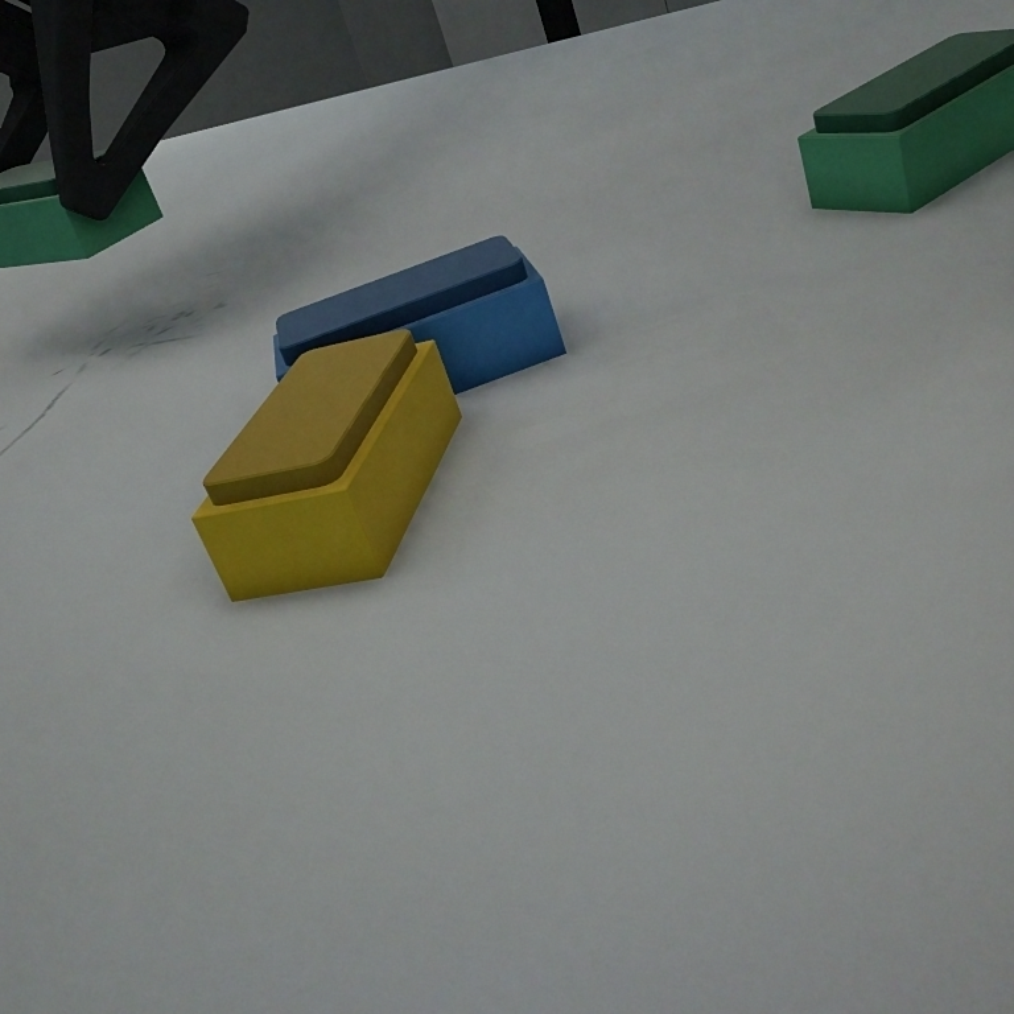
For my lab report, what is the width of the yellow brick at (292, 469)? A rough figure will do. roughly 4 centimeters
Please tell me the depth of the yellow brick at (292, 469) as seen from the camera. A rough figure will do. roughly 23 centimeters
